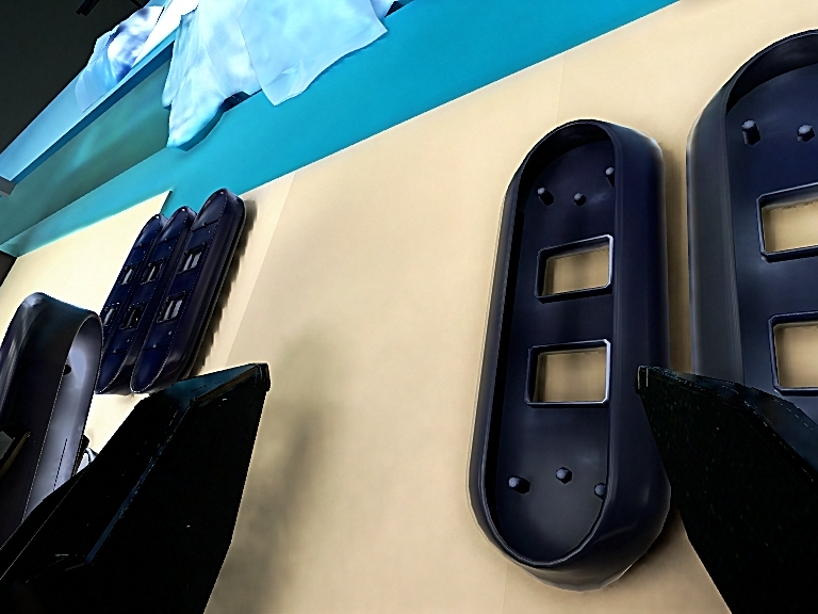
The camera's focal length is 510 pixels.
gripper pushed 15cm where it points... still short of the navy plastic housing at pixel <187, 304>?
Yep

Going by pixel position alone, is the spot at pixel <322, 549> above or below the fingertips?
Below

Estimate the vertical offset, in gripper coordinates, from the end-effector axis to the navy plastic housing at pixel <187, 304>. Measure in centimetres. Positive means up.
-8.6

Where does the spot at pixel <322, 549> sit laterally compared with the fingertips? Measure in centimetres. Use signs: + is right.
-4.5

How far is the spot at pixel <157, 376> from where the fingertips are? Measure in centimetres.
26.9

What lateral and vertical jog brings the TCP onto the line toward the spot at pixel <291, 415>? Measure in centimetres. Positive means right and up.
[-6.8, -9.8]

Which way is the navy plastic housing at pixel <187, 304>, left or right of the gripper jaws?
left

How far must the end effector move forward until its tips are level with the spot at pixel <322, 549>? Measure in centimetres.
5.3

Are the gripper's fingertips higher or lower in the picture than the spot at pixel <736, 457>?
Higher

